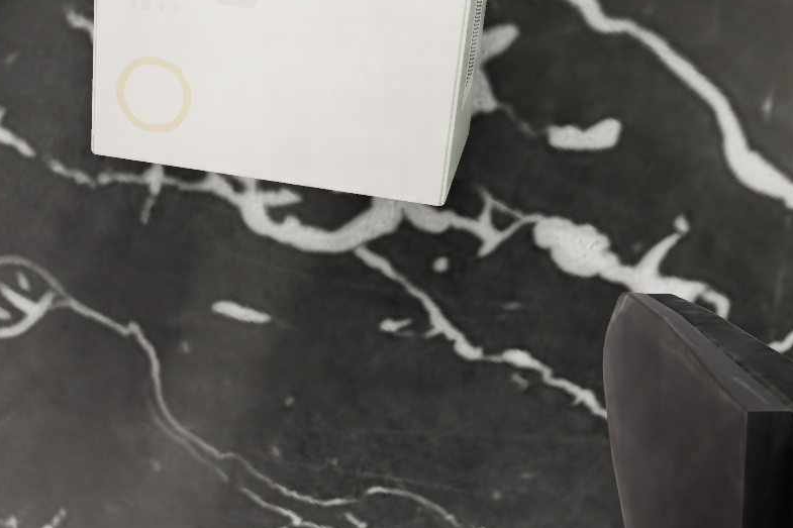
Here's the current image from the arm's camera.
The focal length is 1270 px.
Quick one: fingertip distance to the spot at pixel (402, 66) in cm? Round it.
Around 4 centimeters
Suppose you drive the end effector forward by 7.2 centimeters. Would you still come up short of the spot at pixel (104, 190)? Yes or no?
No
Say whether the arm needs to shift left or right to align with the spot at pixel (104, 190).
Left
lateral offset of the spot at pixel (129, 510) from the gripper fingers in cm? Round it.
Left by 4 centimeters
